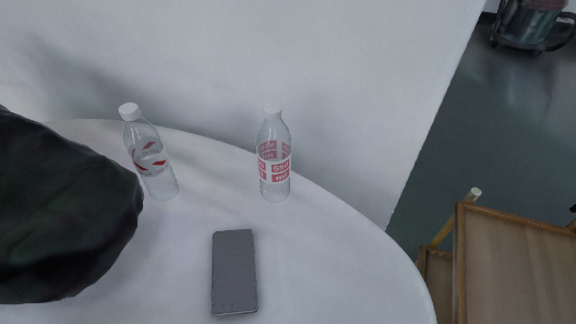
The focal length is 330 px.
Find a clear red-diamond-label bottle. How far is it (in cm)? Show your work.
Pixel: (152, 153)
Opposite edges: (132, 159), (163, 143)
Size in the image = √((163 - 132)² + (159 - 143)²) = 35 px
True size ≈ 5.9 cm
Distance from the camera = focal length × true size / size in the image = 330 × 5.9 / 35 = 55.6 cm
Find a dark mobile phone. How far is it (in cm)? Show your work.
Pixel: (235, 244)
Opposite edges: (211, 273), (256, 273)
Size in the image = 256 - 211 = 45 px
True size ≈ 7.5 cm
Distance from the camera = focal length × true size / size in the image = 330 × 7.5 / 45 = 55.0 cm
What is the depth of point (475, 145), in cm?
194.4
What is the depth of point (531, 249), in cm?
72.0
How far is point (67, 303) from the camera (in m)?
0.535
